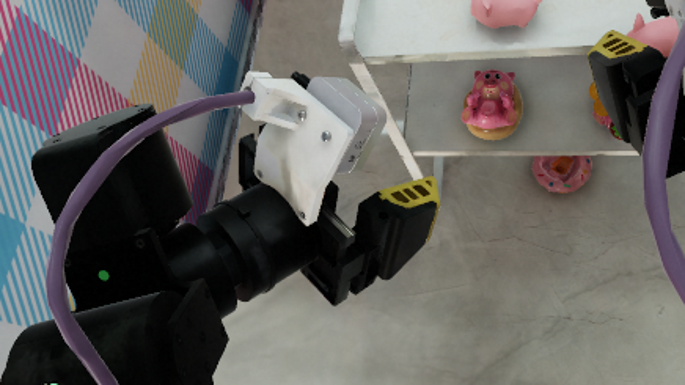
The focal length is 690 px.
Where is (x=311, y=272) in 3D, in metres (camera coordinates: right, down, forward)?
(-0.019, 0.049, 0.427)

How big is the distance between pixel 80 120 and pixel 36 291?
174mm

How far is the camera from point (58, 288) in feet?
0.760

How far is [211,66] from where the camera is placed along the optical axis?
3.133 ft

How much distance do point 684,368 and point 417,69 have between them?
0.387 m

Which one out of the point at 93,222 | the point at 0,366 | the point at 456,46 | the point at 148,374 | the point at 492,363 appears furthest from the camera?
the point at 492,363

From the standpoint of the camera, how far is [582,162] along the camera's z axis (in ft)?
2.453

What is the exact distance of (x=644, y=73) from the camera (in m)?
0.348

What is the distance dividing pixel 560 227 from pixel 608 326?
0.372 ft

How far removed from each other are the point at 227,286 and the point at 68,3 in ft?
1.461

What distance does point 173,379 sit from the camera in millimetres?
291

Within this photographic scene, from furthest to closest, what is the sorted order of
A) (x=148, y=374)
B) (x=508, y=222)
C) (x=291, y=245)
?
1. (x=508, y=222)
2. (x=291, y=245)
3. (x=148, y=374)

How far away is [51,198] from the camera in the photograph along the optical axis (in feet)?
1.058

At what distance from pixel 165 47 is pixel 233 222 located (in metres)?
0.528

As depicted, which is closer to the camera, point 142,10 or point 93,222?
point 93,222

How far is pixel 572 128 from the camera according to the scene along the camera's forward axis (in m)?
0.617

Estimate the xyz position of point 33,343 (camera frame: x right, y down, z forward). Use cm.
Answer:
(-13.1, 6.4, 30.1)

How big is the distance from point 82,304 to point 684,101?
31.3 centimetres

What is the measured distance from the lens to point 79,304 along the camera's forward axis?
0.341m

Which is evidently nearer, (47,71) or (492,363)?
(47,71)

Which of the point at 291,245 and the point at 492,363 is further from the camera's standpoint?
the point at 492,363

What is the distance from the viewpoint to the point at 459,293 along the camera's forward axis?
75.8cm

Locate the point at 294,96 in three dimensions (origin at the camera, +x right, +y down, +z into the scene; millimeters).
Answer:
(-25, -50, 360)
